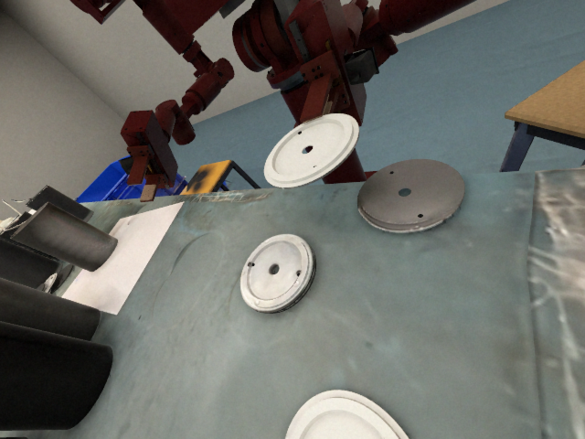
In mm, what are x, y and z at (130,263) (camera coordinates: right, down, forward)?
(-338, 93, 449)

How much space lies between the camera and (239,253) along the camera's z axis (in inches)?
12.24

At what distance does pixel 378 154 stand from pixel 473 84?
0.68 meters

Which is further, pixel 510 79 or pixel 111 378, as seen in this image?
pixel 510 79

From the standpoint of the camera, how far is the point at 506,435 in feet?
0.42

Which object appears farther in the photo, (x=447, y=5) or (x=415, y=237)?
(x=447, y=5)

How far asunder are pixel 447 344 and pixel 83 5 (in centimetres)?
91.3

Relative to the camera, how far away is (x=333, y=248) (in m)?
0.24

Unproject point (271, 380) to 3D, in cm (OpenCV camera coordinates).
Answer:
(-2.0, 13.9, 19.5)

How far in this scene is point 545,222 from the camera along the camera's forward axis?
175mm

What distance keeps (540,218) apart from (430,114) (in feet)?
5.27

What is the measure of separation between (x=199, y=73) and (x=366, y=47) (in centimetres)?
61.5

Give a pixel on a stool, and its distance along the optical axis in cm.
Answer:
(203, 180), 126.2 cm

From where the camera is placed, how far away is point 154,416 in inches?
8.83

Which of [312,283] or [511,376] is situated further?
[312,283]

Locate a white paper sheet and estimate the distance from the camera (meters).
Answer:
(141,241), 0.485 meters

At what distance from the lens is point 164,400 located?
23.0cm

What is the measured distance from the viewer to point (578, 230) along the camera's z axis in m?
0.16

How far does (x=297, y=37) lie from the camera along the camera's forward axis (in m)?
0.24
